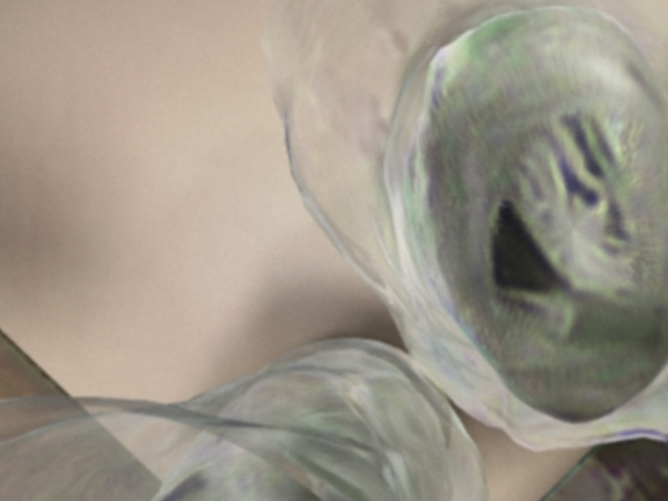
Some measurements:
**Question:** How far from the camera would you say point 108,195 is in millimeters?
**Answer:** 251 mm

**Question:** which of point 215,136 and point 515,315 does the camera see from farther away
**Answer:** point 215,136

**Question:** Point 254,299 — depth in millimeters?
**Answer:** 244 mm

